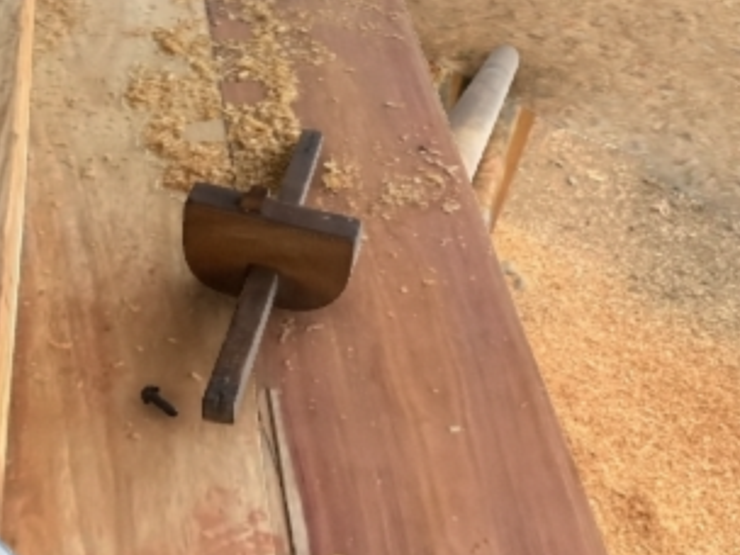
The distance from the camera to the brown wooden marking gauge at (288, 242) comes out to 82.1 centimetres.
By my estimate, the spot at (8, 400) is 77.2 centimetres from the camera.
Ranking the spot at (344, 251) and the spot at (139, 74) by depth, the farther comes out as the spot at (139, 74).
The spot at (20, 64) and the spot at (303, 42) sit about 23.5 centimetres from each other.
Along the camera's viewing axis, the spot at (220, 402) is 73.8 centimetres out.
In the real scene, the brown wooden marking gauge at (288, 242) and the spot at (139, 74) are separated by 27.9 centimetres, point to point.
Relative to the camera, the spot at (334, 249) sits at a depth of 81.7 centimetres.
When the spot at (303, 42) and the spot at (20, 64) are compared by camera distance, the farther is the spot at (303, 42).
